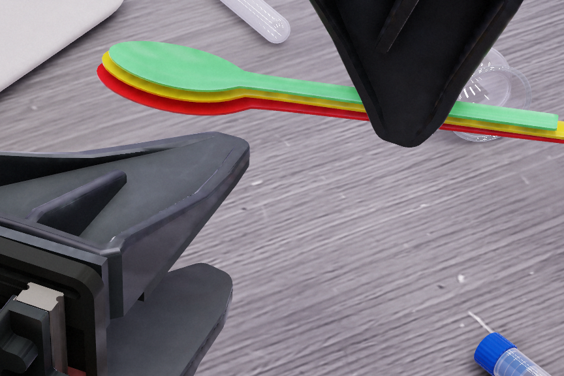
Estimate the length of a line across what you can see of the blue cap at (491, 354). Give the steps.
Real size ≈ 1.3 cm
Edge pixels: (481, 366), (505, 338)
Size in the image = √((505 - 481)² + (366 - 338)²) = 37 px
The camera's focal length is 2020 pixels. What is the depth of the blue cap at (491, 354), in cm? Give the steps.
Distance from the camera = focal length × real size / size in the image = 2020 × 1.3 / 37 = 71.0 cm
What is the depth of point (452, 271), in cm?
74.4
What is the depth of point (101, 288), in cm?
45.3
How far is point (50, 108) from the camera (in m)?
0.813
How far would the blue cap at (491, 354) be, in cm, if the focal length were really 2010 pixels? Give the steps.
Distance from the camera = focal length × real size / size in the image = 2010 × 1.3 / 37 = 70.6 cm
